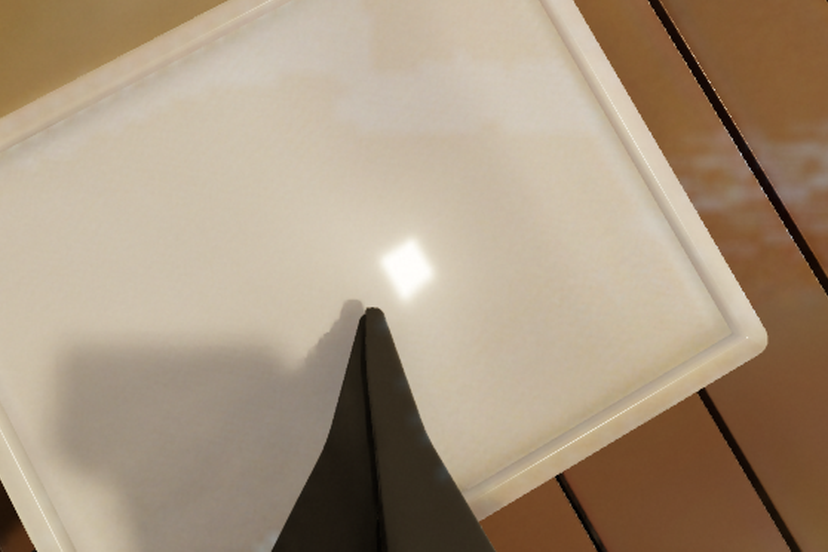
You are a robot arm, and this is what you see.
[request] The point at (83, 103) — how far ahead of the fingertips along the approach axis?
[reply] I'd say 4.0 centimeters.
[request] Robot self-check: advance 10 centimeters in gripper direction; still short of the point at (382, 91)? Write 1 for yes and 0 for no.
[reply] 0
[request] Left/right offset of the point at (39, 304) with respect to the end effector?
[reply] 7.5 centimeters to the left, approximately.
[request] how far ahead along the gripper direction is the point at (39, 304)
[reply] About 0.7 centimeters, forward only.
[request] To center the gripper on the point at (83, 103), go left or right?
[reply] Left!
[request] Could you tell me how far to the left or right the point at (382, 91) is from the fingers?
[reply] Approximately 0.3 centimeters to the right.
